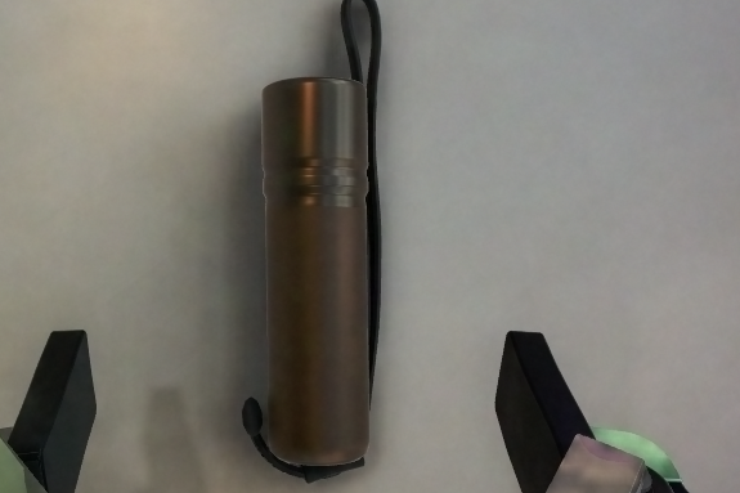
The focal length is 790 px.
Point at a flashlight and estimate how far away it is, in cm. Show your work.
Position in the image: (310, 295)
Edge pixels: (304, 478), (328, 76)
Span in the image = sqrt((328 - 304)**2 + (478 - 76)**2) = 403 px
Physical span ~ 10.0 cm
Distance from the camera = focal length * physical span / span in the image = 790 * 10.0 / 403 = 19.6 cm
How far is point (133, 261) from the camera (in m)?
0.212
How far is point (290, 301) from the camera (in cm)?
18.6
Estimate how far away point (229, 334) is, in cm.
20.9
